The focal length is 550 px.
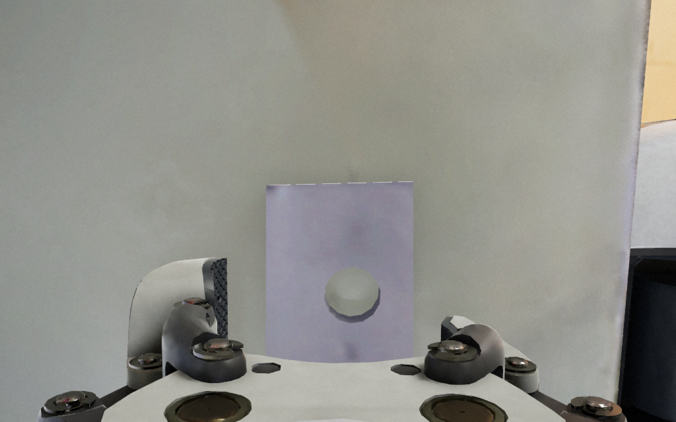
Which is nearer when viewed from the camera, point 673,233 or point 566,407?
point 566,407

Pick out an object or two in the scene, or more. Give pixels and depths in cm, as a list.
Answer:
- rectangular plate (358, 218): 18.1 cm

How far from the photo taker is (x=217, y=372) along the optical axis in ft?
0.309

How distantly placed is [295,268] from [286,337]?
0.023m

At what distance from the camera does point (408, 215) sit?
0.180m

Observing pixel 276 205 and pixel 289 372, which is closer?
pixel 289 372

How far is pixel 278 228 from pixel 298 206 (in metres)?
0.010

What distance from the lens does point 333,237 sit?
181 millimetres

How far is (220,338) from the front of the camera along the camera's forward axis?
3.95 inches

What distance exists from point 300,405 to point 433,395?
2.2cm

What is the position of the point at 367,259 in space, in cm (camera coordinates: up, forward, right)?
(-1.6, 18.1, 1.0)

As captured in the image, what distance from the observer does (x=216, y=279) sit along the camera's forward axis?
6.07 inches

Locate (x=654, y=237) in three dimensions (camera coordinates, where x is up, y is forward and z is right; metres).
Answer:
(-0.029, 0.599, 0.346)

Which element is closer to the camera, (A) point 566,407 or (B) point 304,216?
(A) point 566,407

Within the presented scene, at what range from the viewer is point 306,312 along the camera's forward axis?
0.183 meters

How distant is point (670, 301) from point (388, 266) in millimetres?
681

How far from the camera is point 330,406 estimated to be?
0.085 metres

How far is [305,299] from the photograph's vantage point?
182 millimetres
